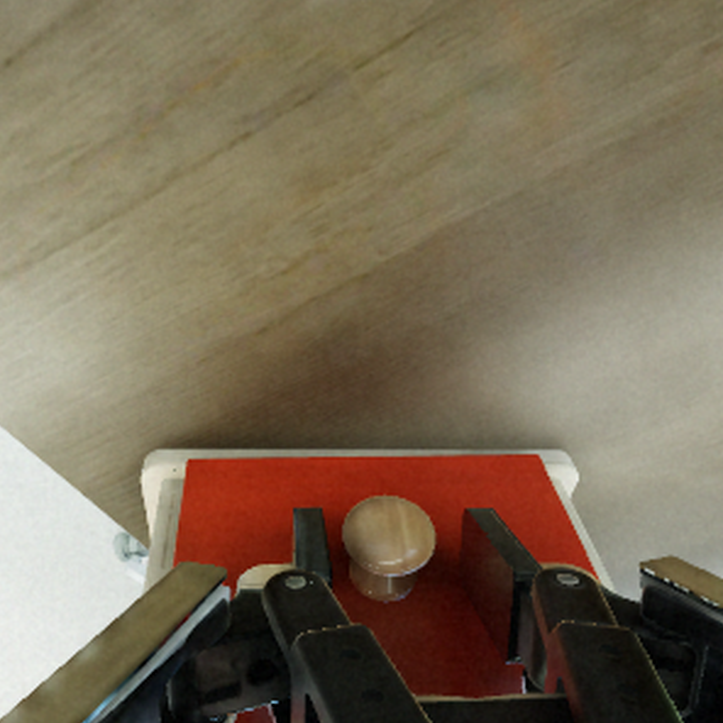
What's the depth of the surface at column 646, row 299 in this frame? Report lengths in centimeters. Tell me briefly.
Somewhere near 19.5 centimeters.
Does the surface at column 384, row 235 lie farther from the camera than the surface at column 333, row 6? True or false?
true
Check which of the surface at column 584, row 633 and the surface at column 367, row 162 is farther from the camera. Answer in a sentence.
The farther one is the surface at column 367, row 162.
I wonder if the surface at column 8, row 636 is further away from the camera than the surface at column 169, row 279. True or false?
true
The surface at column 367, row 162 to the surface at column 646, row 299, how far? Report lengths in centimeters. Tell me briefly.
9.2 centimeters
